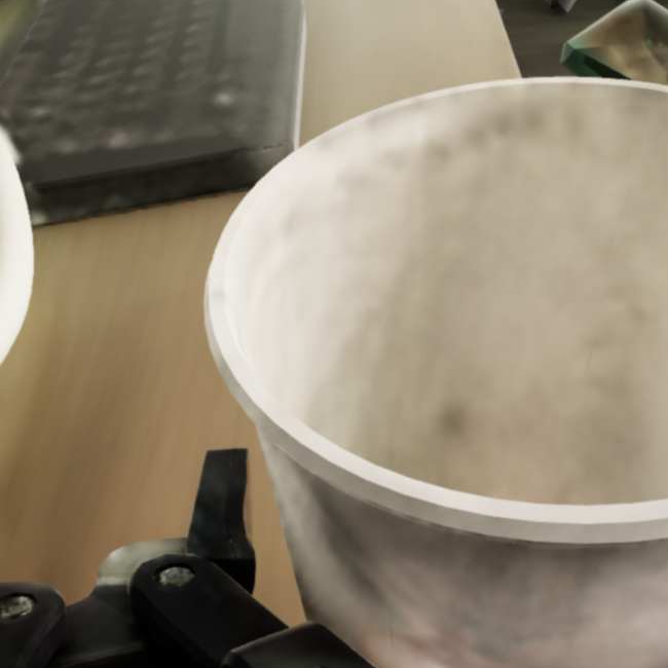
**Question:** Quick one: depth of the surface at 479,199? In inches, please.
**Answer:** Somewhere near 6.3 inches.

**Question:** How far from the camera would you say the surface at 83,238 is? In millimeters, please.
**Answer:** Around 350 millimeters.

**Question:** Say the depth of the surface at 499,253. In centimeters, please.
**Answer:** The camera is 16.6 centimeters from the surface at 499,253.

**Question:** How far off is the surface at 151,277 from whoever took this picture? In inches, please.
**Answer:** About 12.8 inches from the camera.

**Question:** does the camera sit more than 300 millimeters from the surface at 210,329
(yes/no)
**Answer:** No

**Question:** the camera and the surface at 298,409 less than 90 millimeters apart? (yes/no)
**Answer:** No

